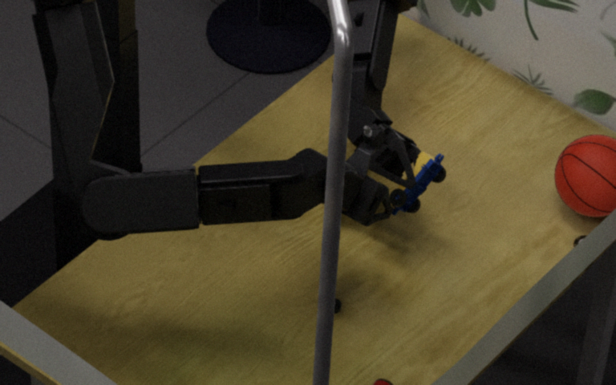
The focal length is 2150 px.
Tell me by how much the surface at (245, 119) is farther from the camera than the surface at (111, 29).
About 1.21m
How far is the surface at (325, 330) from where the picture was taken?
About 2.50m
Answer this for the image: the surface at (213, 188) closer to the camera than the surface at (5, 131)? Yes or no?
Yes
